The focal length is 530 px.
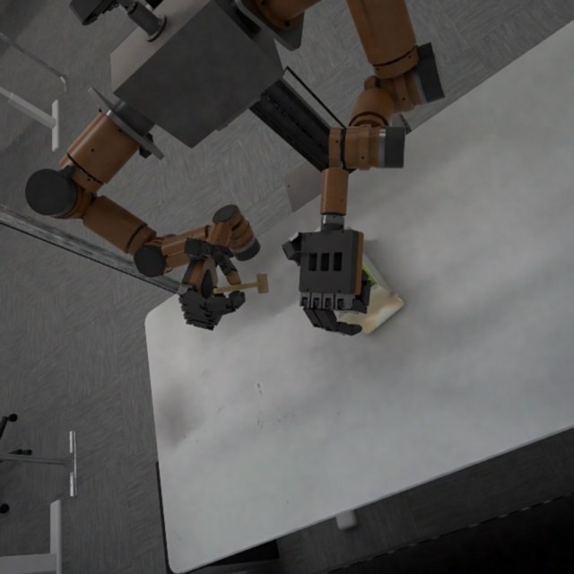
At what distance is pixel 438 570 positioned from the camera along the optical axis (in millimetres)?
1785

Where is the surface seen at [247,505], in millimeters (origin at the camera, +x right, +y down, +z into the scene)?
(-99, 551, 1341)

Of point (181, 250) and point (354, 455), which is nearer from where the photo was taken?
point (354, 455)

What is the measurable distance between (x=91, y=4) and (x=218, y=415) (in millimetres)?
1049

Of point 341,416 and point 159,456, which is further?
point 159,456

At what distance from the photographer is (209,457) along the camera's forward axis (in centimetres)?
146.5

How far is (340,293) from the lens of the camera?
3.189ft

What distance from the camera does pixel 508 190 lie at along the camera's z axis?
1196 millimetres

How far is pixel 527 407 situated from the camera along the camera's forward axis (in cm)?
102.9

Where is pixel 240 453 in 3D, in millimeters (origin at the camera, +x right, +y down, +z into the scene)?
(-122, 441, 1406)

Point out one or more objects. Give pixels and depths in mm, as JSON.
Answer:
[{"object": "light brown wooden mallet", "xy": [263, 278], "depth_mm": 1189}]

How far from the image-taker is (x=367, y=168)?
100.0cm

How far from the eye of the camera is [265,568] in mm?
2173

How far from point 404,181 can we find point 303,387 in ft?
1.933

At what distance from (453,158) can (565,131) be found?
248 mm

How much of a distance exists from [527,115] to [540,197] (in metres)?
0.219

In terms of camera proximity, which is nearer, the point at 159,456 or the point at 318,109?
the point at 159,456

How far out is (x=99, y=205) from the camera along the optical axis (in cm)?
149.6
